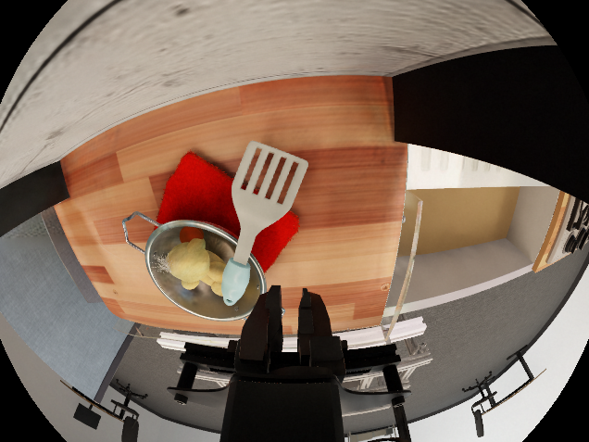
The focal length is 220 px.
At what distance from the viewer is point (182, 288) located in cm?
16.8

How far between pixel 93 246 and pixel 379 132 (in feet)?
1.010

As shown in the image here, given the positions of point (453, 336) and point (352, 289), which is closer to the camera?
point (352, 289)

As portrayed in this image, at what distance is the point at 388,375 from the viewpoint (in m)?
0.069

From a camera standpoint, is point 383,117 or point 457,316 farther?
point 457,316

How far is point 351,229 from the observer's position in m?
0.163

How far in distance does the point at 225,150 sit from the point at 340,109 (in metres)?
0.080

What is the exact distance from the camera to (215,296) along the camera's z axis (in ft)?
0.581

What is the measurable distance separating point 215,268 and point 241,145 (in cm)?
8.7

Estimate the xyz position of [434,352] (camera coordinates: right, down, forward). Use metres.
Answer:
(1.123, 1.052, 1.270)

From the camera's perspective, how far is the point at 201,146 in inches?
5.31

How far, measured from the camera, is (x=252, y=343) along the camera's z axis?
0.075m

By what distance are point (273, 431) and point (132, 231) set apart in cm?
20.3

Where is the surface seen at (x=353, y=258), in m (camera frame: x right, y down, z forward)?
(0.049, 0.032, 0.176)

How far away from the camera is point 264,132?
5.18 inches

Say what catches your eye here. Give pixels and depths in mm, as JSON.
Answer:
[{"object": "spatula", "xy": [256, 208], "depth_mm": 111}]

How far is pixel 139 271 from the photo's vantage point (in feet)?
0.622
